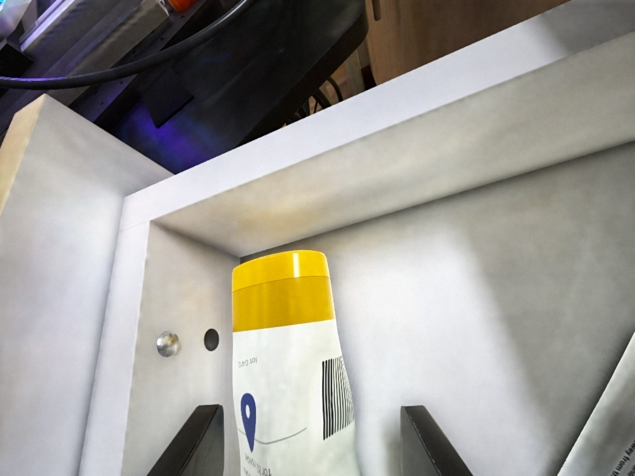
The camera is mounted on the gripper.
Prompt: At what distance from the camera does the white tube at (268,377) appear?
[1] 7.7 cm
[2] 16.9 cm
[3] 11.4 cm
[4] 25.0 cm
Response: 1

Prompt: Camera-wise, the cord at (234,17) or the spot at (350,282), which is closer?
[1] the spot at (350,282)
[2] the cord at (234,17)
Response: 1

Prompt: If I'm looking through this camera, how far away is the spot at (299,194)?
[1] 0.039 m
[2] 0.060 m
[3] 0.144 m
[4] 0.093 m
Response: 4

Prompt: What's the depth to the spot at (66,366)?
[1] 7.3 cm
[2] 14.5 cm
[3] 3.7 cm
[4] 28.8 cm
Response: 1

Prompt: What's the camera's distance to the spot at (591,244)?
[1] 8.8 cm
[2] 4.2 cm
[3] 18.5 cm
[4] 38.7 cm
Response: 1

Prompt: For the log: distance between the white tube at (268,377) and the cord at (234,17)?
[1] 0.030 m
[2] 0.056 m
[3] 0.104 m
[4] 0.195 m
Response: 4

